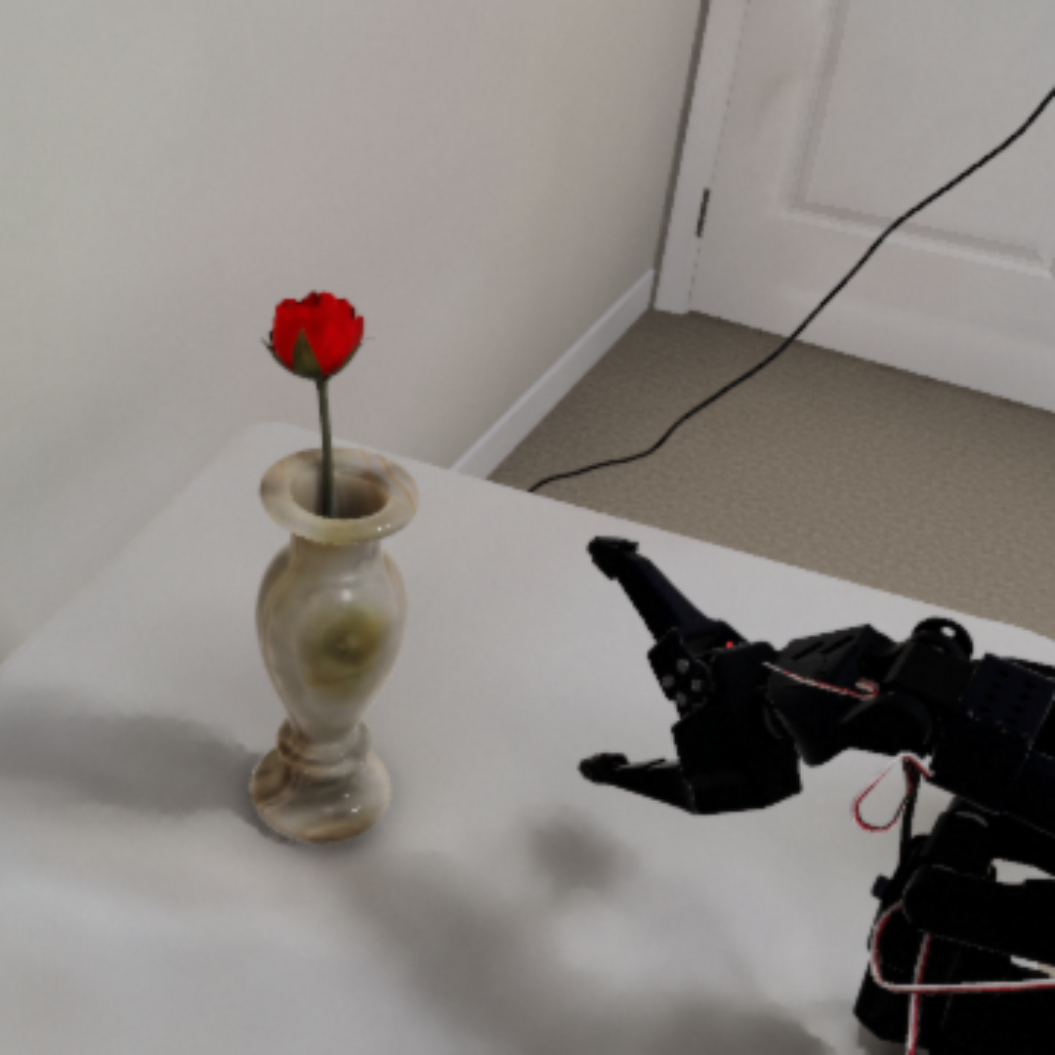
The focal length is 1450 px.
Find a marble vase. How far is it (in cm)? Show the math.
Position in the image: (332, 766)
Opposite edges: (258, 642), (401, 647)
Span in pixels = √((401 - 258)² + (647 - 642)²) = 143 px
Real span ≈ 6.8 cm
Depth = focal length · real span / span in pixels = 1450 · 6.8 / 143 = 69.0 cm
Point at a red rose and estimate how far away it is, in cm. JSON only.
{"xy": [315, 350], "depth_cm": 64.2}
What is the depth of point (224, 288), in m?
1.537
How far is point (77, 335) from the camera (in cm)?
133.5
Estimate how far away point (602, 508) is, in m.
2.424
